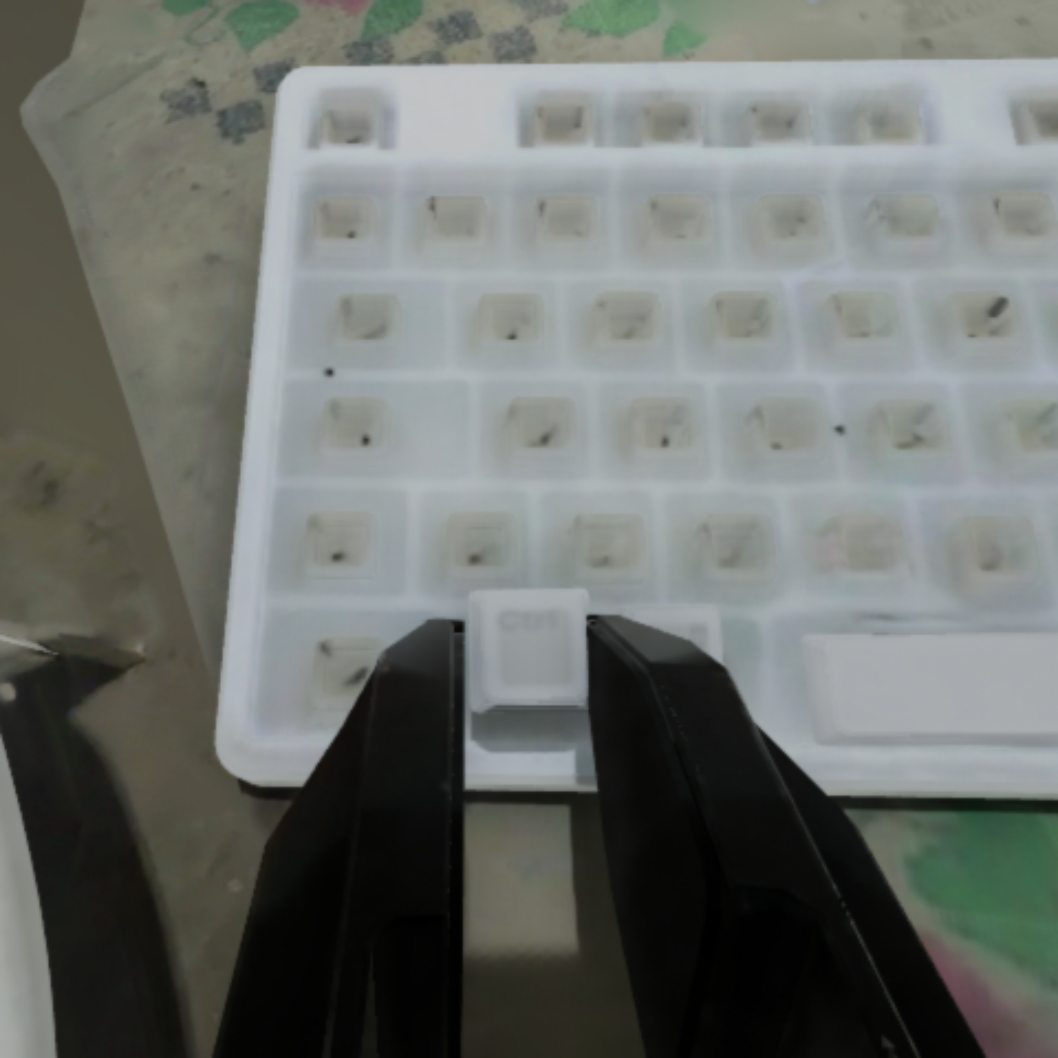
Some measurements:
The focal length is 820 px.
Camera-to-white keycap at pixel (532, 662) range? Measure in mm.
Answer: About 102 mm
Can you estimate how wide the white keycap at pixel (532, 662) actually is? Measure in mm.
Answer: About 15 mm
